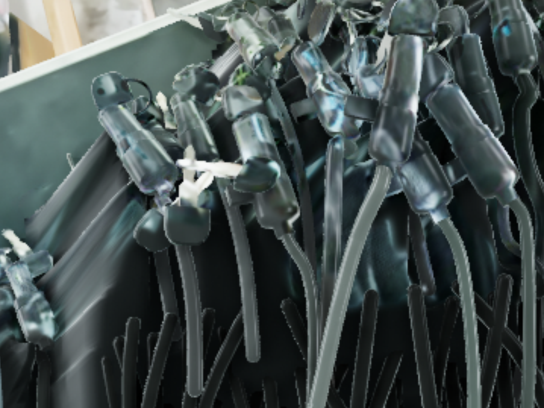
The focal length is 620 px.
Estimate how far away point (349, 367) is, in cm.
32.3
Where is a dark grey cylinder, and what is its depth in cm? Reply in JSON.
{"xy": [402, 67], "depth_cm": 27.4}
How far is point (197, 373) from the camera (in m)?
0.300
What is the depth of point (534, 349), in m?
0.281
